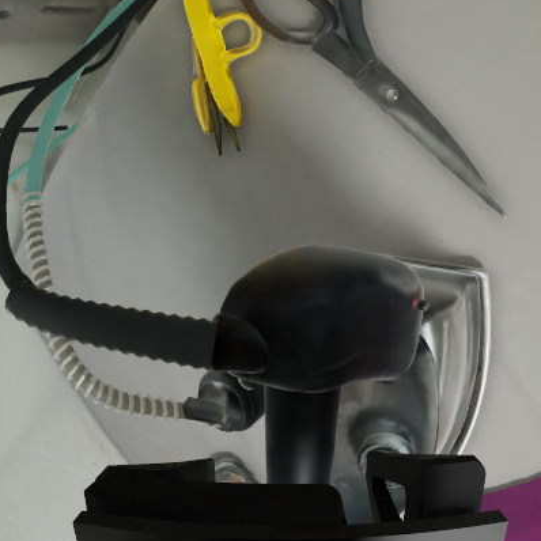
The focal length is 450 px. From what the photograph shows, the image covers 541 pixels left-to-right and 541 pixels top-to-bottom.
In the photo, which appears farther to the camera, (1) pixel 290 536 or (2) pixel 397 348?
(2) pixel 397 348

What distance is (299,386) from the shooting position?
0.144m

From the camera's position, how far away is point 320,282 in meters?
0.143

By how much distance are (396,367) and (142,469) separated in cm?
10.5

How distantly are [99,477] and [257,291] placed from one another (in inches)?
3.03

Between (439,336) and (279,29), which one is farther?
(279,29)

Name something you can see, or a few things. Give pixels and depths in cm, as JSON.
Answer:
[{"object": "steam hose", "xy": [31, 204], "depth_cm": 17.8}, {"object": "scissors", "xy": [431, 136], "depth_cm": 22.2}, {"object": "black iron power cord", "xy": [129, 324], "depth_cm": 13.3}, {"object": "yellow thread snips", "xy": [219, 79], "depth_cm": 27.2}]

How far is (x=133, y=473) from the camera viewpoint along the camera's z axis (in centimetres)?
11.5

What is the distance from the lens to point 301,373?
141 millimetres

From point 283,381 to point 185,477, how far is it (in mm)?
48

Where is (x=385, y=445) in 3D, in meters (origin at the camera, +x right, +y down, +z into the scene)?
(0.054, 0.082, 0.197)

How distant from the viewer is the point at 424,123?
0.223 m

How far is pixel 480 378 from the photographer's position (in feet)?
0.777

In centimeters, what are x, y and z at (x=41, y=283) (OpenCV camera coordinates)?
(-9.3, 0.4, 16.7)

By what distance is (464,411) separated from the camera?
9.57 inches

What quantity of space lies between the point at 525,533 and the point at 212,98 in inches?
14.58

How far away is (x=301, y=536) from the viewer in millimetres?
86

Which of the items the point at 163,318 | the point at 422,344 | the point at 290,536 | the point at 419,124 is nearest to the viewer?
the point at 290,536
